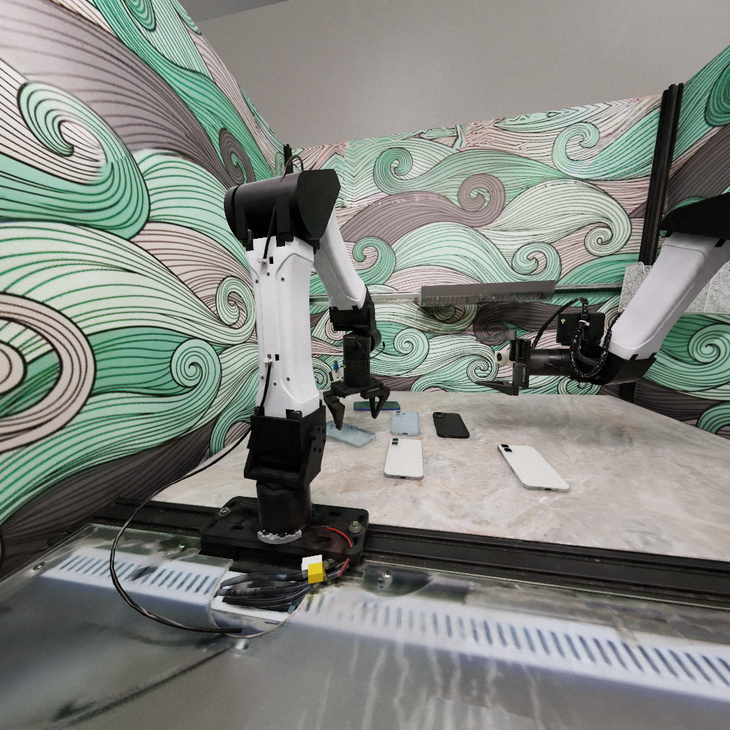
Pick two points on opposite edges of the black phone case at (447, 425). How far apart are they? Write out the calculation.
Actual size ~ 7.6 cm
Endpoints: (434, 425), (465, 425)
Size in pixels = 465 - 434 = 31 px
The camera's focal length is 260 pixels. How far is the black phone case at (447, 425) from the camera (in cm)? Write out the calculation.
Depth = focal length * actual size / size in pixels = 260 * 7.6 / 31 = 63.7 cm
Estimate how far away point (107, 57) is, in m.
0.408
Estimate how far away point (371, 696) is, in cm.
19.4
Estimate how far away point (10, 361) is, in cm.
31.6
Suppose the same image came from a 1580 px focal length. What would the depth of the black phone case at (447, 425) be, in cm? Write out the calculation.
Depth = focal length * actual size / size in pixels = 1580 * 7.6 / 31 = 387.4 cm
